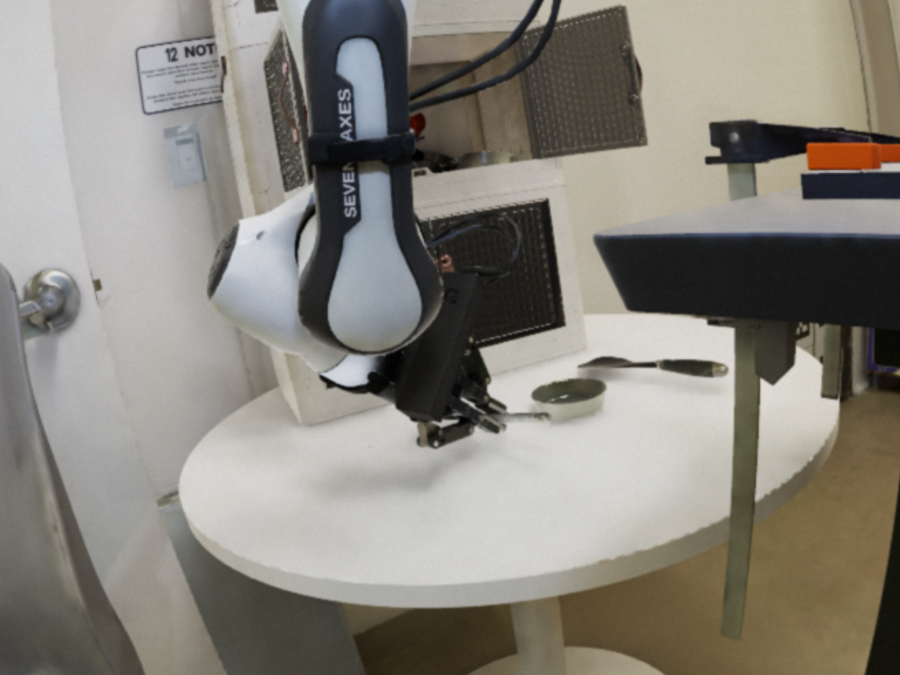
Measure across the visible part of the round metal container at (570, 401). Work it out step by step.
Actual span: about 9.4 cm
Opposite edges: (532, 399), (604, 399)
Apparent span = 604 - 532 = 72 px
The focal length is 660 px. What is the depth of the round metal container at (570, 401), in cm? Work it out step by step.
Depth = focal length * actual span / apparent span = 660 * 9.4 / 72 = 86.2 cm
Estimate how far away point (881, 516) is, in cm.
162.4
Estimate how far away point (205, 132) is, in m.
1.045
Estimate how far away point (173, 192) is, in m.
1.039
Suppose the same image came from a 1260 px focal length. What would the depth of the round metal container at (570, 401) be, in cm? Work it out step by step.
Depth = focal length * actual span / apparent span = 1260 * 9.4 / 72 = 164.5 cm
